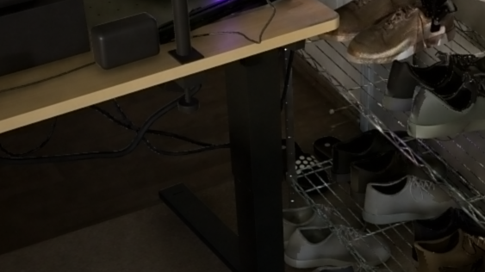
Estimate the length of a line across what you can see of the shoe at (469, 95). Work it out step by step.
Actual size ≈ 12.2 cm
Edges: (464, 73), (478, 129)
Apparent size = √((478 − 464)² + (129 − 73)²) = 58 px
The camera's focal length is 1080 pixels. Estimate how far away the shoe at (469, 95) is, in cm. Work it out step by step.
Depth = focal length × actual size ÷ apparent size = 1080 × 12.2 ÷ 58 = 227.2 cm
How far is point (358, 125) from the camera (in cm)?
335.7
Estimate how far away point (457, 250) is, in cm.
249.6
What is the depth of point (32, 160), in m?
2.143
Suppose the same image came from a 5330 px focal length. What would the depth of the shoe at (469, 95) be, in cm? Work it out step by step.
Depth = focal length × actual size ÷ apparent size = 5330 × 12.2 ÷ 58 = 1121.1 cm
